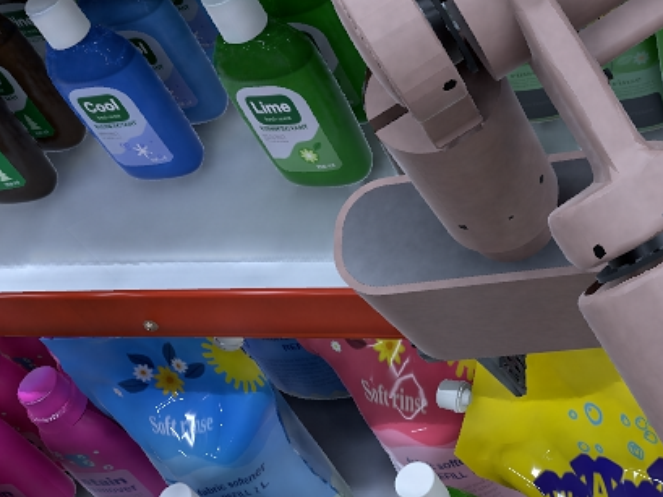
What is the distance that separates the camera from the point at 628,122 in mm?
332

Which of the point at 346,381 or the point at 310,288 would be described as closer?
the point at 310,288

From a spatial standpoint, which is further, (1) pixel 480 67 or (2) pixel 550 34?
(1) pixel 480 67

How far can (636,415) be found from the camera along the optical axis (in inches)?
30.36

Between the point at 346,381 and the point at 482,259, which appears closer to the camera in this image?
the point at 482,259

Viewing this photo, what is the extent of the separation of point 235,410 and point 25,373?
31.4cm

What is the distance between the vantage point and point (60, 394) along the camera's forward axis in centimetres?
105.5

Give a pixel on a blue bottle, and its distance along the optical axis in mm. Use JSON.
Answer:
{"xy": [120, 109], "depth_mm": 865}

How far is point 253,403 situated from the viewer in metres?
0.94

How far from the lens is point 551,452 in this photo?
0.84m

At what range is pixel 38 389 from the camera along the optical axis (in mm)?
1054

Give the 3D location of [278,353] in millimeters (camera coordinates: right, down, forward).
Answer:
(-48, 95, 1103)

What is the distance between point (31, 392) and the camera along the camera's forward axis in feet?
3.46

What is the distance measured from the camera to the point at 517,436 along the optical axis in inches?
33.13

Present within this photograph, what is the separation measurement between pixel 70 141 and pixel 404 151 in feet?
2.14

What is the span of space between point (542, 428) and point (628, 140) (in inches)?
20.77

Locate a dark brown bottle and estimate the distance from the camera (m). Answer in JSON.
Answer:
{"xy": [5, 162], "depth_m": 0.942}

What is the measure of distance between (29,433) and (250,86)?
54.9cm

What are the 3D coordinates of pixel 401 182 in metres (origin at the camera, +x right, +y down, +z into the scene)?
(0.029, -0.028, 0.509)
